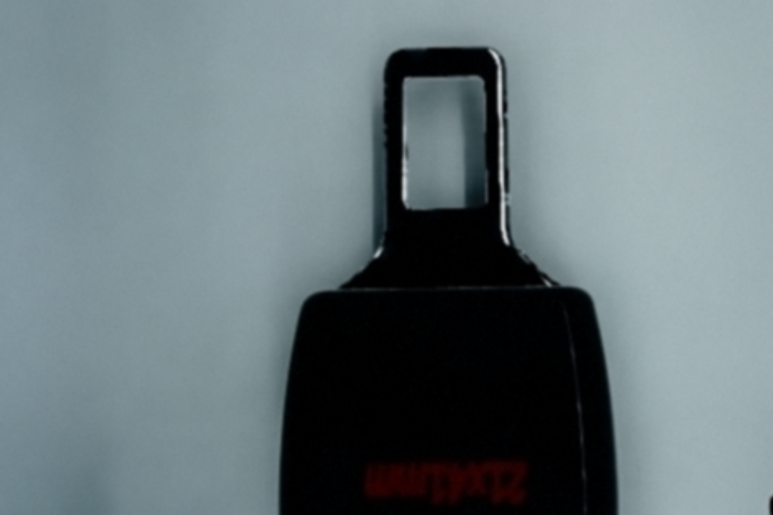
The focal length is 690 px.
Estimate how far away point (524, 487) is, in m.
0.094
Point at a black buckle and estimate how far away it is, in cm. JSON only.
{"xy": [440, 442], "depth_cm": 9.6}
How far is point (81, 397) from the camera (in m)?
0.126
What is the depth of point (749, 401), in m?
0.125
